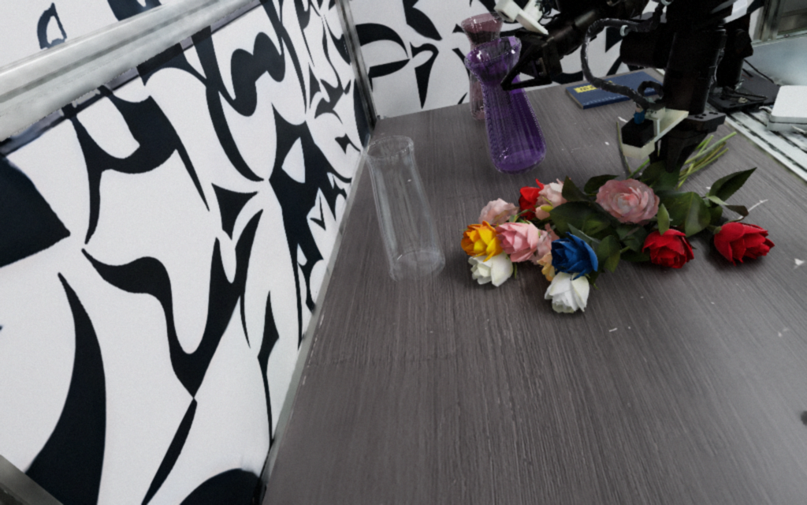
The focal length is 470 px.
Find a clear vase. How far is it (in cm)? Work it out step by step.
Position in the image: (416, 243)
Edges: (384, 137), (421, 282)
Size in the image = sqrt((421 - 384)^2 + (282 - 137)^2) = 150 px
True size: about 20.8 cm
Distance = focal length * true size / size in the image = 470 * 20.8 / 150 = 65.2 cm
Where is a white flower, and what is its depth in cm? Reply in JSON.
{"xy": [560, 296], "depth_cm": 57.3}
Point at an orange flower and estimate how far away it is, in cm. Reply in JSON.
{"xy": [486, 245], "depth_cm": 64.9}
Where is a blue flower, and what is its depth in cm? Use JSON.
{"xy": [595, 250], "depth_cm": 58.4}
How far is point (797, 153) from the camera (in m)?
0.748
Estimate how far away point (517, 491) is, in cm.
42.0
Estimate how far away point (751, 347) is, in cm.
48.9
